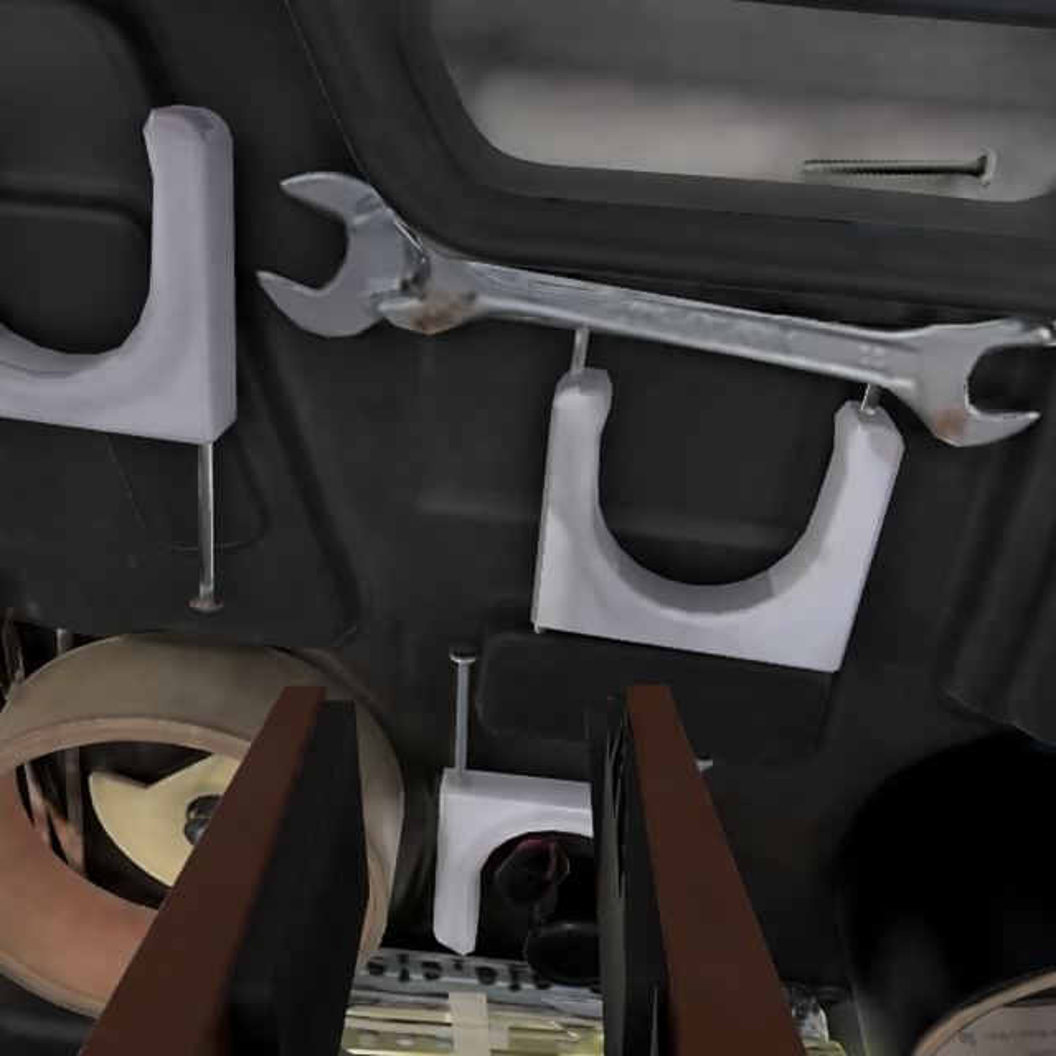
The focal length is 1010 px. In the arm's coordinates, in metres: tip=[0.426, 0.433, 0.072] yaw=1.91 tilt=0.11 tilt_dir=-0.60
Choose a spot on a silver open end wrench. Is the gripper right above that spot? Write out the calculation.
Silver open end wrench: pixel (936, 377)
Going straight down, the gripper lands at: (542, 449)
Offset right in the image ≈ 0.065 m
Offset up in the image ≈ 0.021 m
Image right, in the arm's axes = (cos(yaw), sin(yaw)) = (cos(1.91), sin(1.91)) = (-0.333, 0.943)
Image up, in the arm's axes = (-sin(yaw), cos(yaw)) = (-0.943, -0.333)
Move = offset right × image right + offset up × image up = 0.065 × (-0.333, 0.943) + 0.021 × (-0.943, -0.333) = (-0.041, 0.054) m
Target = tip + move = (0.426, 0.433) + (-0.041, 0.054) = (0.385, 0.487) m
Length of the move = √((-0.041)² + 0.054²) = 0.068 m
Lined up (within 0.02 m)? 0.068 ≥ 0.02, so no
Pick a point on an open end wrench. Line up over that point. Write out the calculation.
Open end wrench: pixel (357, 296)
Going straight down, the gripper lands at: (542, 449)
Offset right in the image ≈ -0.032 m
Offset up in the image ≈ 0.030 m
Image right, in the arm's axes = (cos(yaw), sin(yaw)) = (cos(1.91), sin(1.91)) = (-0.333, 0.943)
Image up, in the arm's axes = (-sin(yaw), cos(yaw)) = (-0.943, -0.333)
Move = offset right × image right + offset up × image up = -0.032 × (-0.333, 0.943) + 0.030 × (-0.943, -0.333) = (-0.018, -0.040) m
Target = tip + move = (0.426, 0.433) + (-0.018, -0.040) = (0.408, 0.393) m
Length of the move = √((-0.018)² + (-0.040)²) = 0.044 m
Lined up already (within 0.02 m)? 0.044 ≥ 0.02, so no
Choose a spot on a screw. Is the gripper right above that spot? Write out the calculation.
Screw: pixel (847, 167)
Going straight down, the gripper lands at: (542, 449)
Offset right in the image ≈ 0.048 m
Offset up in the image ≈ 0.051 m
Image right, in the arm's axes = (cos(yaw), sin(yaw)) = (cos(1.91), sin(1.91)) = (-0.333, 0.943)
Image up, in the arm's axes = (-sin(yaw), cos(yaw)) = (-0.943, -0.333)
Move = offset right × image right + offset up × image up = 0.048 × (-0.333, 0.943) + 0.051 × (-0.943, -0.333) = (-0.064, 0.028) m
Target = tip + move = (0.426, 0.433) + (-0.064, 0.028) = (0.362, 0.461) m
Length of the move = √((-0.064)² + 0.028²) = 0.070 m
Lined up (within 0.02 m)? 0.070 ≥ 0.02, so no
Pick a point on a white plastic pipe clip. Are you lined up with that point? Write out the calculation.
White plastic pipe clip: pixel (467, 799)
Going straight down, the gripper lands at: (542, 449)
Offset right in the image ≈ -0.015 m
Offset up in the image ≈ -0.074 m
Image right, in the arm's axes = (cos(yaw), sin(yaw)) = (cos(1.91), sin(1.91)) = (-0.333, 0.943)
Image up, in the arm's axes = (-sin(yaw), cos(yaw)) = (-0.943, -0.333)
Move = offset right × image right + offset up × image up = -0.015 × (-0.333, 0.943) + (-0.074) × (-0.943, -0.333) = (0.075, 0.010) m
Target = tip + move = (0.426, 0.433) + (0.075, 0.010) = (0.501, 0.443) m
Length of the move = √(0.075² + 0.010²) = 0.076 m
Lined up (within 0.02 m)? 0.076 ≥ 0.02, so no
